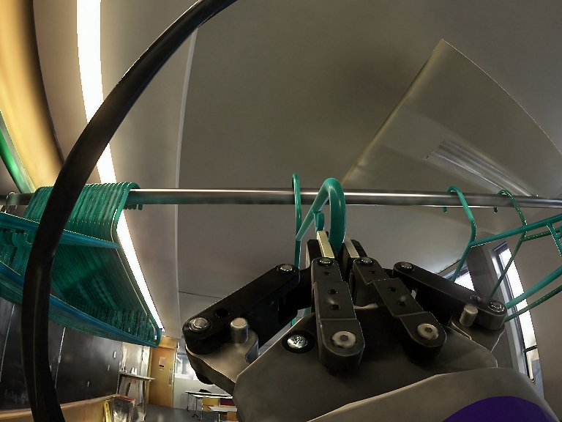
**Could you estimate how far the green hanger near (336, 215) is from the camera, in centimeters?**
roughly 13.8 centimeters

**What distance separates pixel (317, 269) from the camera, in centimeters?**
roughly 11.5 centimeters

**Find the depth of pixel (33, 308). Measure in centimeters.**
roughly 2.7 centimeters

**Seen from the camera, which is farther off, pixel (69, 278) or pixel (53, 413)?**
pixel (69, 278)

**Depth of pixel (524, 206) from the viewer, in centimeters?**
roughly 40.6 centimeters

